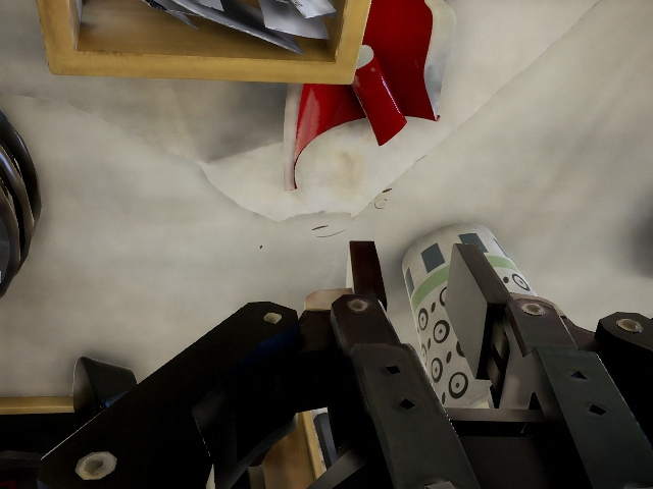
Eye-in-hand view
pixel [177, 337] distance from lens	14.7 inches.
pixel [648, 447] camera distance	3.3 inches.
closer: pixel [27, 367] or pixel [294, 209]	Pixel [294, 209].
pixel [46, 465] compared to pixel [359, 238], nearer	Pixel [46, 465].
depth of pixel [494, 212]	13.6 inches.
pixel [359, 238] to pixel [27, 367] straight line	8.6 inches.
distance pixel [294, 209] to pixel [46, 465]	9.1 inches.
